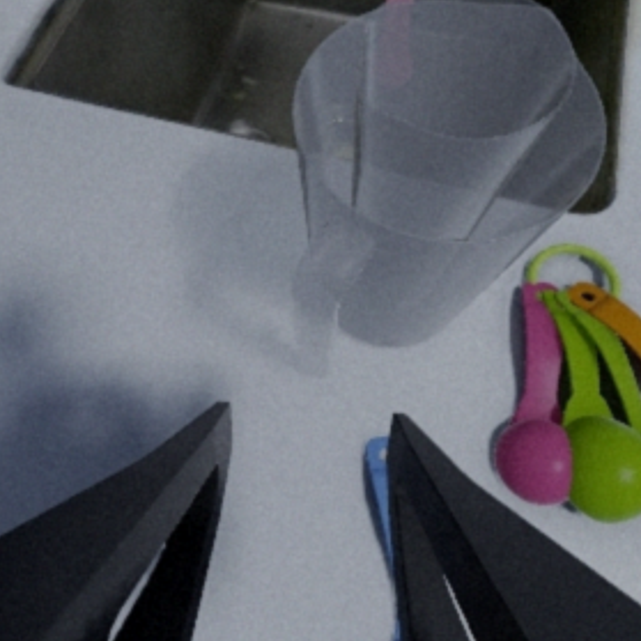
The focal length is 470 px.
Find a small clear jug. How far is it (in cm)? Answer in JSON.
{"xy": [416, 95], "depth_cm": 17.2}
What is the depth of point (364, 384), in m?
0.237
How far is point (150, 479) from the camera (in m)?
0.071
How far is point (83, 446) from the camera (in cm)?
22.9
